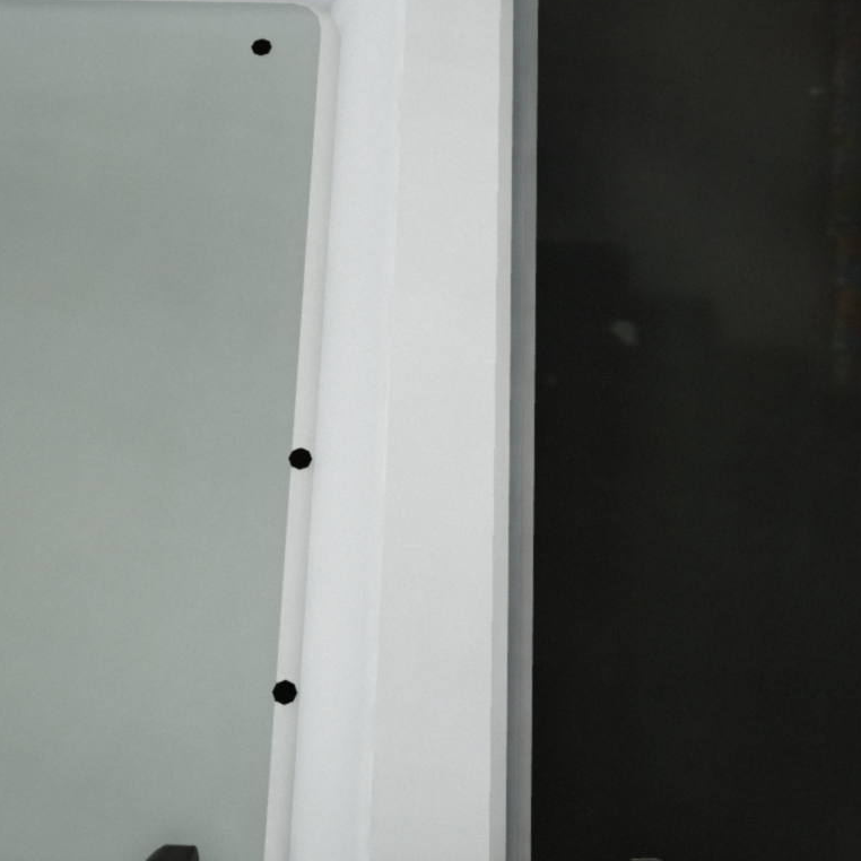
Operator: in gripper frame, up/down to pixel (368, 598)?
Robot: 1.2 cm up.
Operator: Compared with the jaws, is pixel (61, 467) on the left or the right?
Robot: I'm going with left.
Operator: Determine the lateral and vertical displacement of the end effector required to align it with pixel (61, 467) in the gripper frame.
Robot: The alignment correction needed for pixel (61, 467) in the gripper frame is 4.1 cm to the left and 1.5 cm up.
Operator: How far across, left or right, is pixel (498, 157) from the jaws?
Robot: 0.8 cm to the right to line up with pixel (498, 157).
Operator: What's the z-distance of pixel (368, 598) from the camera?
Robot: It's roughly 13.1 cm from the lens.
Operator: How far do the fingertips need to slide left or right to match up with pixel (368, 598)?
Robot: Maybe 0.5 cm to the left.
